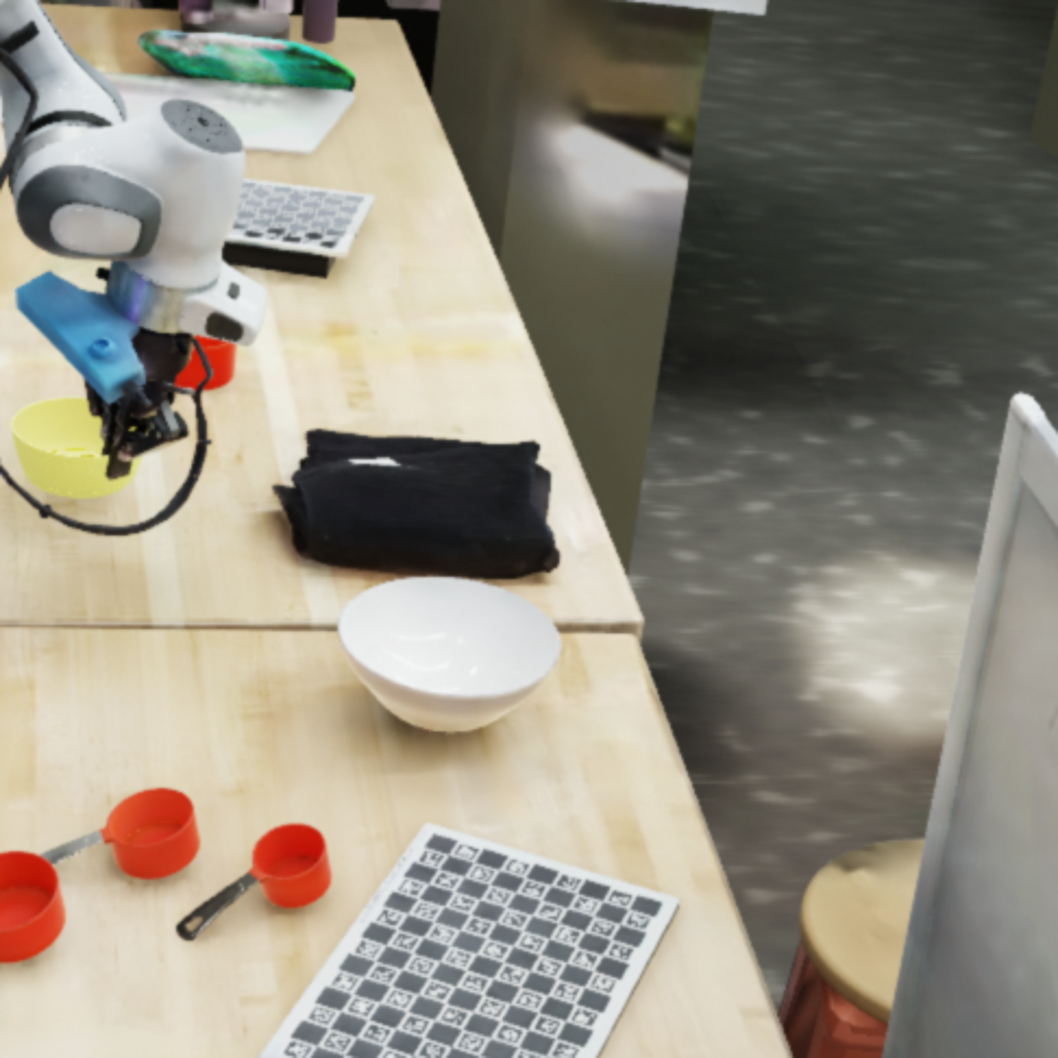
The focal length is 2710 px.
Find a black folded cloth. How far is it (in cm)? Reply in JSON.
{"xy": [368, 514], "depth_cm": 233.2}
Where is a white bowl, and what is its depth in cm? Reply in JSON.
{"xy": [432, 675], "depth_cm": 217.4}
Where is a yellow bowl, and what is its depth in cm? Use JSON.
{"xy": [66, 445], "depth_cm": 241.3}
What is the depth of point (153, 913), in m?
1.890
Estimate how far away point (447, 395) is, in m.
2.650
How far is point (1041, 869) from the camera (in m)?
1.800
